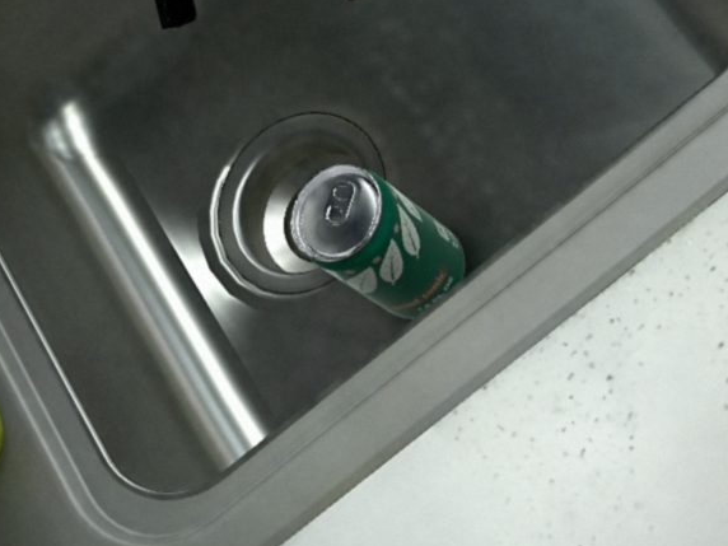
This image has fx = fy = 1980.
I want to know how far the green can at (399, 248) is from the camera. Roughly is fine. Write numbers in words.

One hundred five centimetres

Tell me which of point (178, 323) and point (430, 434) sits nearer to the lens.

Point (430, 434)

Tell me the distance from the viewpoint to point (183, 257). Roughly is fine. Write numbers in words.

One hundred twenty centimetres

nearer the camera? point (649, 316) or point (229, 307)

Point (649, 316)

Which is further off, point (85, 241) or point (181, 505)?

Point (85, 241)

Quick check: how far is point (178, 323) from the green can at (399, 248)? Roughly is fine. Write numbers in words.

Nineteen centimetres

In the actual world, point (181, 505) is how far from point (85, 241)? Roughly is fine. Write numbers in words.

Twenty-five centimetres

